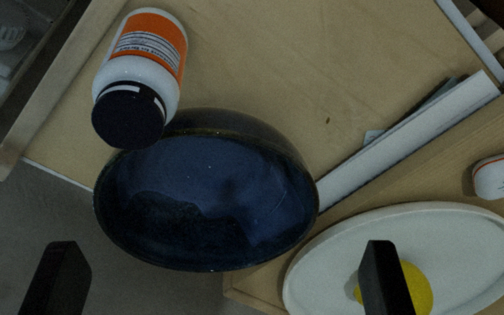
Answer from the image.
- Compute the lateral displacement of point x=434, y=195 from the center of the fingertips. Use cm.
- 18.1 cm to the right
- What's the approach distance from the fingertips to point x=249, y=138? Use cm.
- 12.8 cm
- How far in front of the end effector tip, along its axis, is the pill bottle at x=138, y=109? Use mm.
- 90 mm
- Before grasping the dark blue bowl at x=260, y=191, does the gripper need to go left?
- no
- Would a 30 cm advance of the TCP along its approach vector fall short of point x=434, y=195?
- no
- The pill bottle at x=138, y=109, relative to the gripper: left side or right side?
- left
